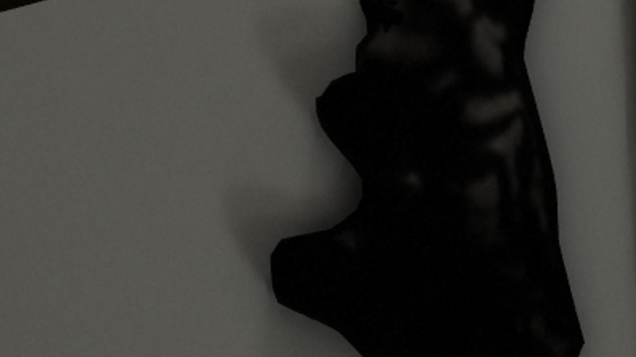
The Euclidean distance from the black cloth at (447, 212) to point (125, 183) measures 12 cm.
The range from the camera to point (293, 106) is 45 cm.
As far as I can tell, the black cloth at (447, 212) is 42 cm from the camera.
The camera is separated from point (109, 77) by 46 cm.
